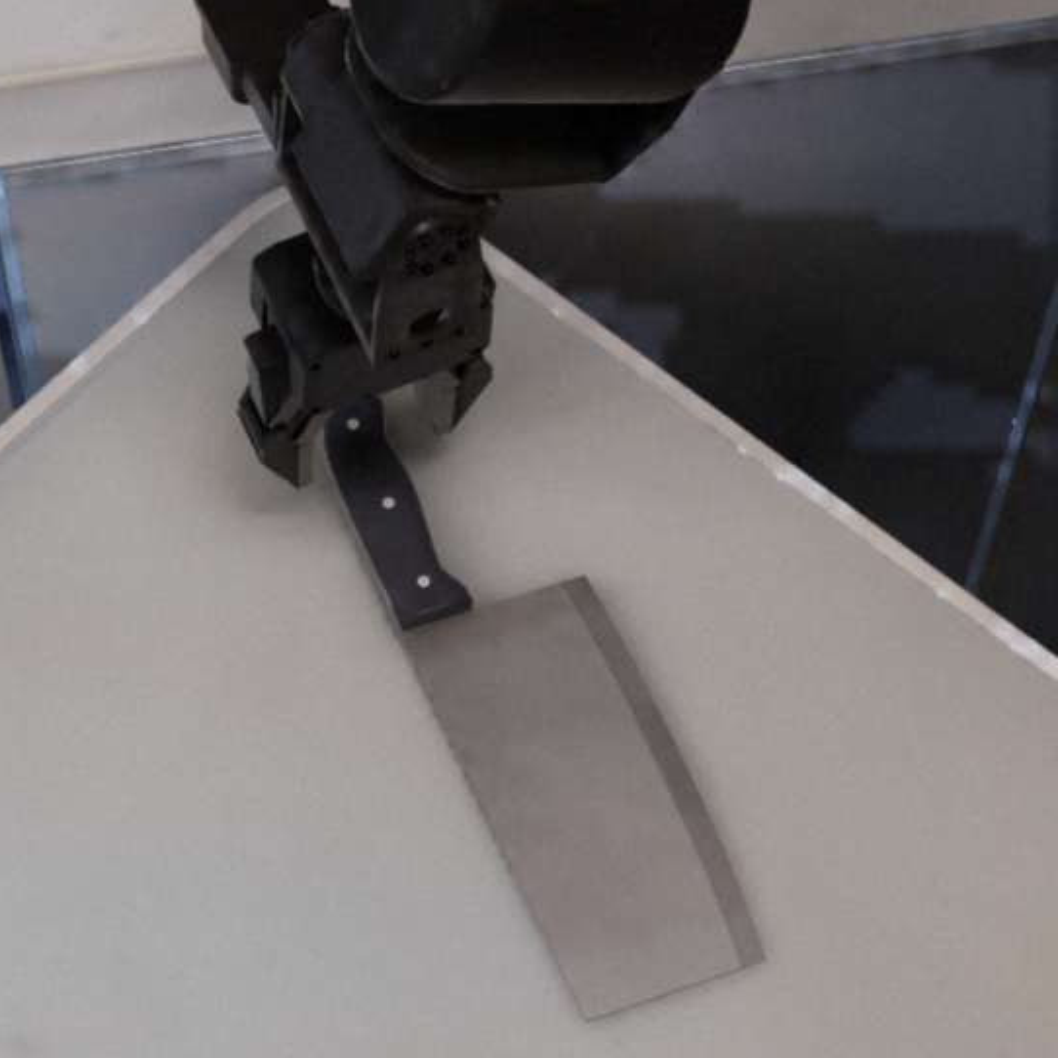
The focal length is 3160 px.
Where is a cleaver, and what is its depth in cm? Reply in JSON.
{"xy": [563, 732], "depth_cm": 127.4}
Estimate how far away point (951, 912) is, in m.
1.233
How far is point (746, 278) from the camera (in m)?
1.531
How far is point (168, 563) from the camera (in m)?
1.335
